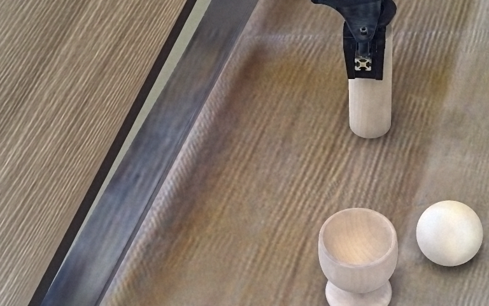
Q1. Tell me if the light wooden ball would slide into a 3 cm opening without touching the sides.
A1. no

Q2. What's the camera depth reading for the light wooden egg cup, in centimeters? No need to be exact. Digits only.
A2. 75

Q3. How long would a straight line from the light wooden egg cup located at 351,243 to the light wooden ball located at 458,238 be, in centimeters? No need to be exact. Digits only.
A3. 7

